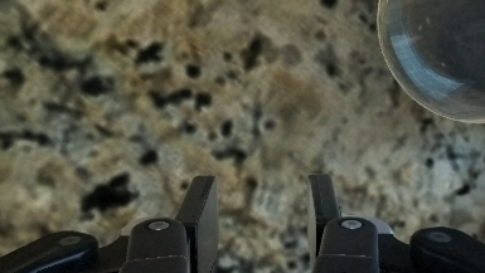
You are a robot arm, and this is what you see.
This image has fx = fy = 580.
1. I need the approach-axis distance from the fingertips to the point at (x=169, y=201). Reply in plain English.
The fingertips would come level with the point at (x=169, y=201) after a forward move of 1.9 in.
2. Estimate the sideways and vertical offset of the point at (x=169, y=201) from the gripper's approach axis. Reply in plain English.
The in-plane displacement from the gripper axis to the point at (x=169, y=201) amounts to 1.5 in left and 0.7 in down.
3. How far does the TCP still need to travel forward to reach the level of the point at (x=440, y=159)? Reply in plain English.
In the pointing direction, the distance still to close between the jaws and the point at (x=440, y=159) is 3.0 in.
